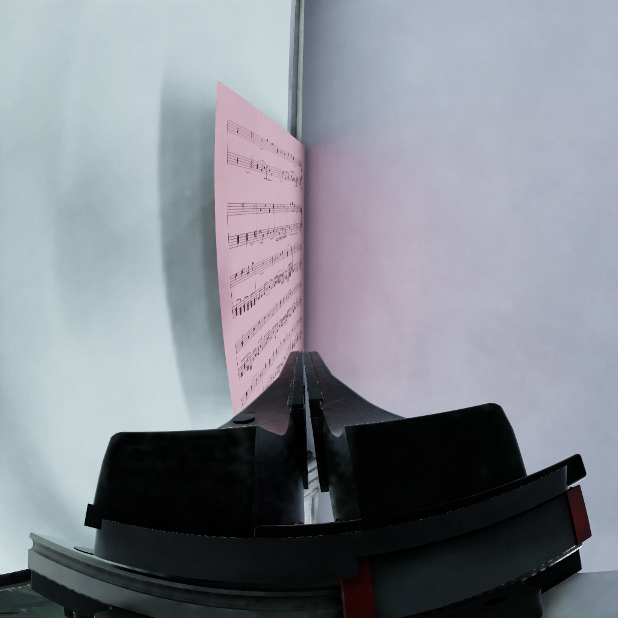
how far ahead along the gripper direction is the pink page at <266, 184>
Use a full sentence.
The forward distance from the fingertips along the gripper's axis to the pink page at <266, 184> is 0.144 m.
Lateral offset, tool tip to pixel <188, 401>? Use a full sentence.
Centering the tool tip on pixel <188, 401> calls for a sideways translation of 0.110 m to the left.
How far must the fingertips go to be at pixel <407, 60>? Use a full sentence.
The distance from the fingertips to pixel <407, 60> is 0.270 m.
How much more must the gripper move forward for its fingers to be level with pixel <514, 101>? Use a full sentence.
The approach-axis offset between the TCP and pixel <514, 101> is 0.128 m.
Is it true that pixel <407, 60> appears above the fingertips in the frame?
Yes.
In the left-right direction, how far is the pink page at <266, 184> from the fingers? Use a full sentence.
Relative to the jaws, the side-to-side position of the pink page at <266, 184> is 0.020 m to the left.
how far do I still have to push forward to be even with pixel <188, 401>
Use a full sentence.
Measured along the approach axis, the fingertips are short of pixel <188, 401> by 0.041 m.
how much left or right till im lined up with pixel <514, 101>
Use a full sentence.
Seen from the wrist camera, pixel <514, 101> is offset from the fingertips by 0.165 m to the right.
